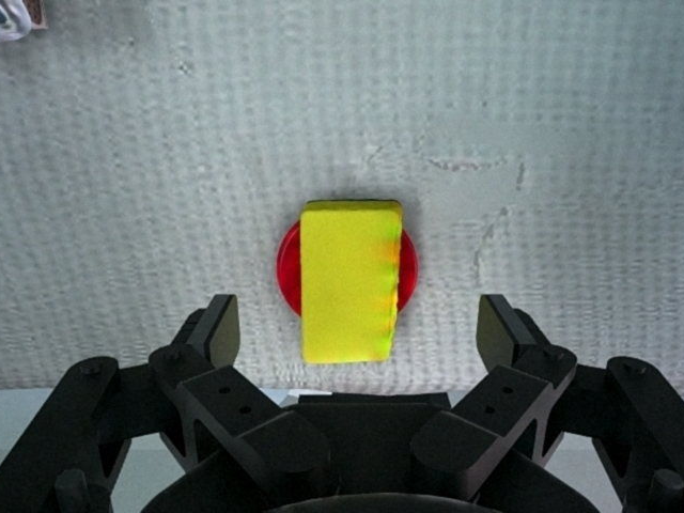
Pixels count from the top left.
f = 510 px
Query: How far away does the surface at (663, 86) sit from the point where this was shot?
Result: 315 mm
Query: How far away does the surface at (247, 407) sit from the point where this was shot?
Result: 105 mm
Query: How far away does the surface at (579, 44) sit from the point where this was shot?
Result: 307 mm
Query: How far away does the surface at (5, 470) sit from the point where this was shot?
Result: 95 mm
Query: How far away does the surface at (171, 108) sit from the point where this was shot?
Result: 321 mm
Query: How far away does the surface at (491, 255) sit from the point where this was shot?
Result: 355 mm
